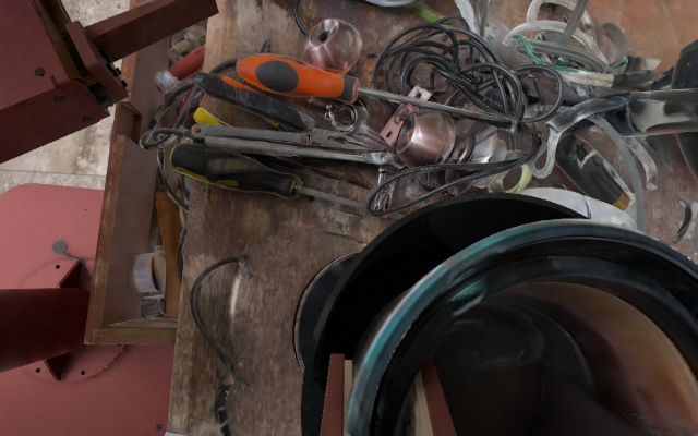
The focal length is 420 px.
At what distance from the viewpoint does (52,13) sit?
0.21 m

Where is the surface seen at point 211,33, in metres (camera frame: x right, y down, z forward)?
(-0.135, -0.180, 0.407)

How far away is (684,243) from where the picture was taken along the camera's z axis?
432mm

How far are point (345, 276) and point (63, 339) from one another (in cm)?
82.1

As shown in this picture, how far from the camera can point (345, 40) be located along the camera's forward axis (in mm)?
366

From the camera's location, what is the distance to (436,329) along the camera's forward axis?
0.311 feet

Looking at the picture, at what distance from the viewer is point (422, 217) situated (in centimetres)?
13.6

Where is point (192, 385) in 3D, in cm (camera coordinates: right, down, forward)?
(-13.4, 14.3, 35.7)

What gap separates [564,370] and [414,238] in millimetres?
73

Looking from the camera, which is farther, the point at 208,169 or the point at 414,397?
the point at 208,169

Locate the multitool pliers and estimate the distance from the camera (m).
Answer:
(290, 119), 0.373 m

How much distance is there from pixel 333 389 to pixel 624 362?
9.4 cm

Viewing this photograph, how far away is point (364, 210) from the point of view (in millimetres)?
398

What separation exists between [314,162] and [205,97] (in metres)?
0.12

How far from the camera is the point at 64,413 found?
851 millimetres

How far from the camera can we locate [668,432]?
120 millimetres

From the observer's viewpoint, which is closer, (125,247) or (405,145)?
(405,145)

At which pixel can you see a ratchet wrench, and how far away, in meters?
(213,142), 0.354 meters

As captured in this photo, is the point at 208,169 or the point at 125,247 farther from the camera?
the point at 125,247
